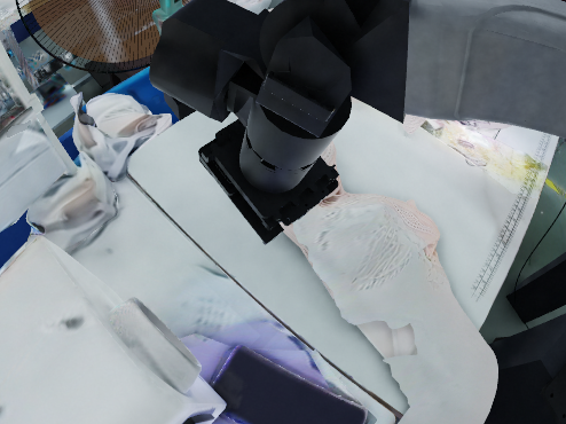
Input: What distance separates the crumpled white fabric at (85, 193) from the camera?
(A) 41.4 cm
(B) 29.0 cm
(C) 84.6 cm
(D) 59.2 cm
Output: (A) 41.4 cm
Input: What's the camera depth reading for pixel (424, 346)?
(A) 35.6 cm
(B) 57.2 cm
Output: (A) 35.6 cm
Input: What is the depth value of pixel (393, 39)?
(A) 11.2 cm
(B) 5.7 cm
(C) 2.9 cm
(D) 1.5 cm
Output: (A) 11.2 cm
